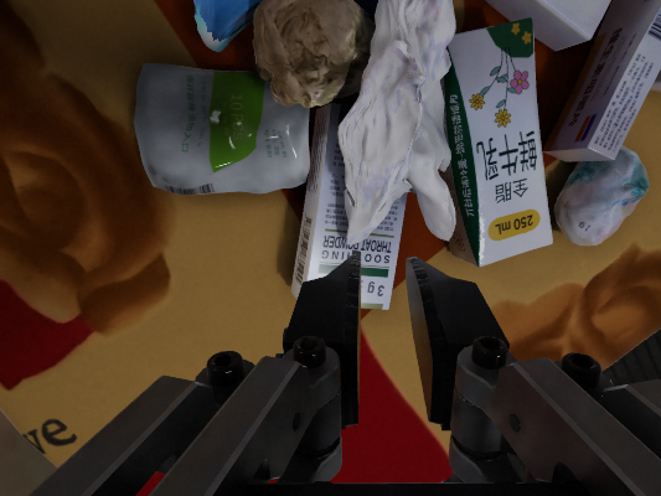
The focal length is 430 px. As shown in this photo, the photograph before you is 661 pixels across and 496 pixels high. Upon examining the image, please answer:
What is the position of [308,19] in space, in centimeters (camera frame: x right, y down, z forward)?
(-0.9, -9.5, 17.8)

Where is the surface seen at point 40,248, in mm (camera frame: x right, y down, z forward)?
(-152, 0, 234)

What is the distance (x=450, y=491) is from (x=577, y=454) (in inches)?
0.57

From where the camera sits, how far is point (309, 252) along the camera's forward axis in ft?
0.742

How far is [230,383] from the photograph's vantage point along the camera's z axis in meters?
0.065

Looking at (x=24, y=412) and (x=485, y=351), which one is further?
(x=24, y=412)

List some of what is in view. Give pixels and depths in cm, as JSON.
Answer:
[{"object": "crumpled white tissue", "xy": [398, 138], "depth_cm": 18.5}, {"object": "white medicine box", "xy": [593, 137], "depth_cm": 22.2}]

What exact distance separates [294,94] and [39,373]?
0.211 metres

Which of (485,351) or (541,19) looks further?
(541,19)

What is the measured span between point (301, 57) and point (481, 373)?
16.2 centimetres

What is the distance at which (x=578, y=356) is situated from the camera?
64mm

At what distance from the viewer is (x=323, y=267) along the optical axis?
0.747 feet

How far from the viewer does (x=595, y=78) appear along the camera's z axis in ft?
0.789

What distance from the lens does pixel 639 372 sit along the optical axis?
3.356 feet

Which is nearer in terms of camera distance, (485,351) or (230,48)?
(485,351)

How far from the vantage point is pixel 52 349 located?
0.248 meters

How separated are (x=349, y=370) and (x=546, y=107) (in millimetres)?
253

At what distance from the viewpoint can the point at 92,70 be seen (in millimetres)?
217
